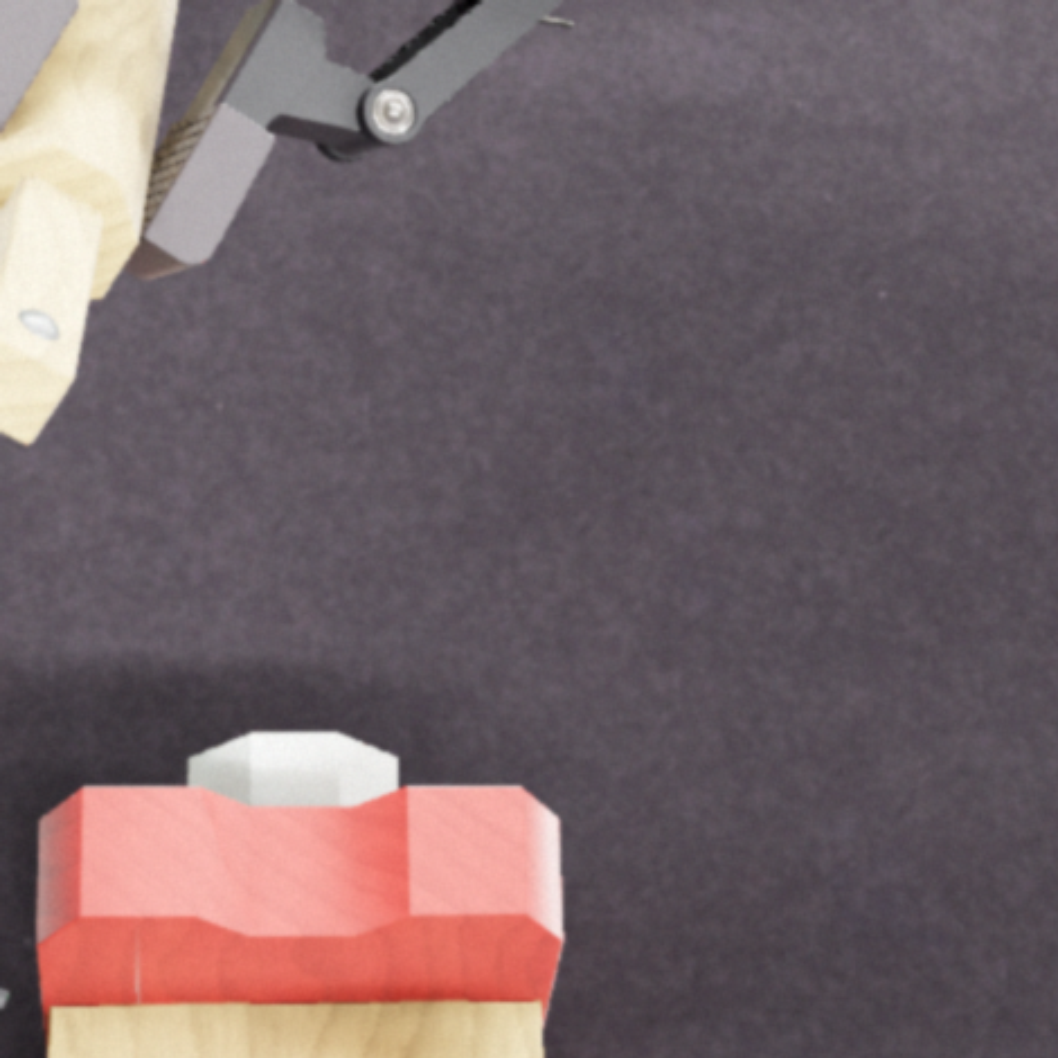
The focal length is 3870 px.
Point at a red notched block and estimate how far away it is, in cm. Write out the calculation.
Position in the image: (381, 906)
Edges: (36, 921), (560, 892)
Size in pixels = √((560 − 36)² + (921 − 892)²) = 525 px
Physical size ≈ 5.9 cm
Distance from the camera = focal length × physical size ÷ size in pixels = 3870 × 5.9 ÷ 525 = 43.5 cm
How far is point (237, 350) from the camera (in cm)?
56.4
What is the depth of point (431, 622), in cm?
54.7
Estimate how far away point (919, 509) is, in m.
0.565
